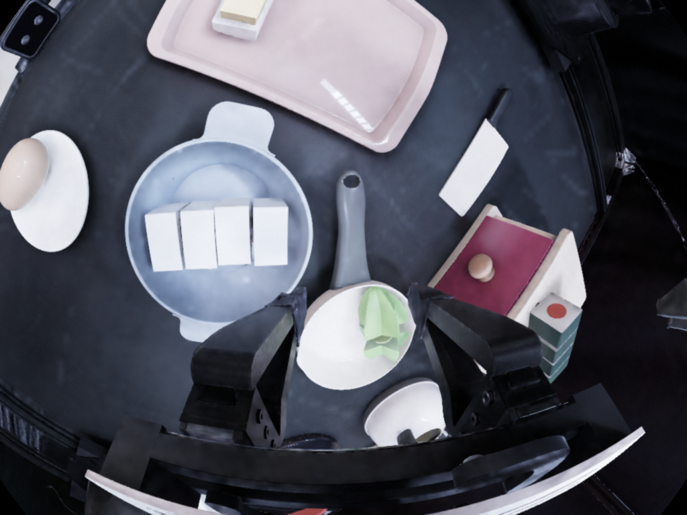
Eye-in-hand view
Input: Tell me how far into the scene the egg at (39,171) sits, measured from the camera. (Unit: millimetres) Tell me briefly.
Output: Its depth is about 108 millimetres.
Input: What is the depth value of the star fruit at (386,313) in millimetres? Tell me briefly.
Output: Estimated at 240 millimetres.
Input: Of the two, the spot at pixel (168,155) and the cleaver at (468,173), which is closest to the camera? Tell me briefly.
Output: The spot at pixel (168,155) is closest.
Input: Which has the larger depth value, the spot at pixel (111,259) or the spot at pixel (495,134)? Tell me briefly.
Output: The spot at pixel (495,134) is further.
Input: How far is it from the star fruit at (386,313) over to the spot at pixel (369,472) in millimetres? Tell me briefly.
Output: roughly 193 millimetres
